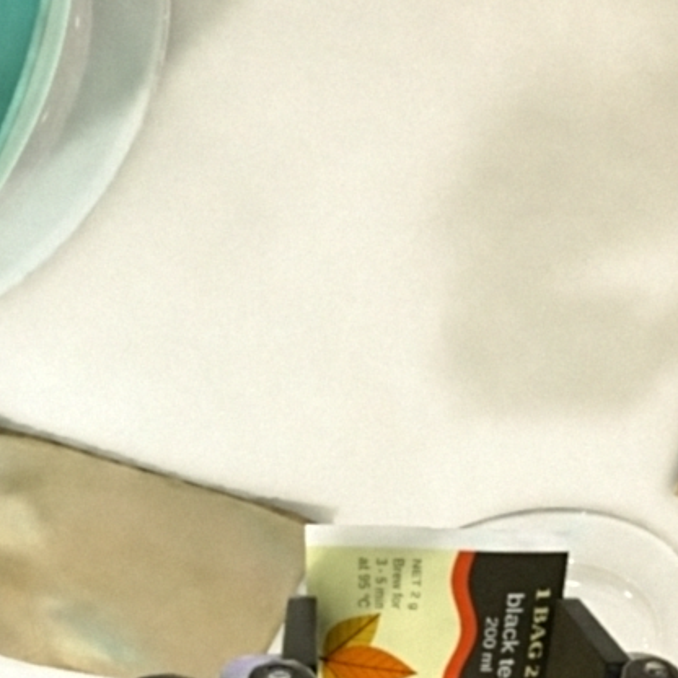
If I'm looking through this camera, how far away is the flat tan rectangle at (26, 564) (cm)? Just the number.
21.8
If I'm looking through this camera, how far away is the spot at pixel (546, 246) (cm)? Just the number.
21.5
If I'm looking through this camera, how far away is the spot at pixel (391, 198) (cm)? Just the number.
20.7
